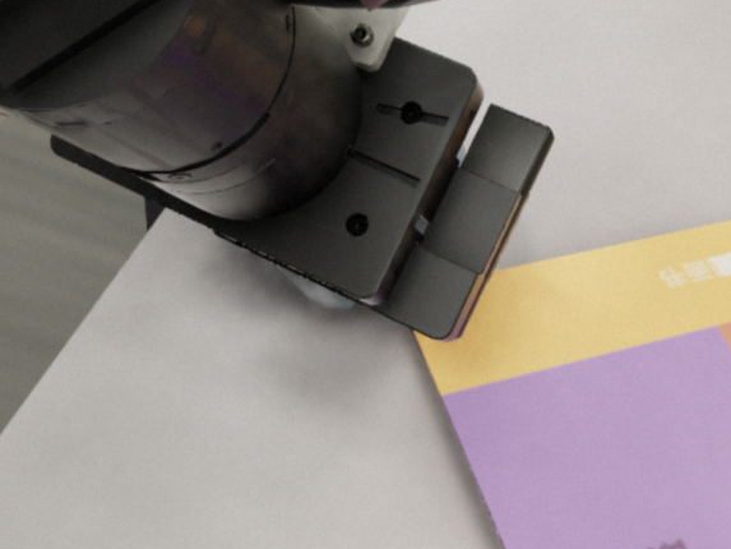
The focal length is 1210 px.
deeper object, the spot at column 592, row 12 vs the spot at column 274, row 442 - the spot at column 592, row 12
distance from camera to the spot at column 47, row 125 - 22.1 cm
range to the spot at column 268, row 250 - 30.5 cm
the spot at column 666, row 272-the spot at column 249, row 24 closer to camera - the spot at column 249, row 24
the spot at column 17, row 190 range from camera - 145.2 cm
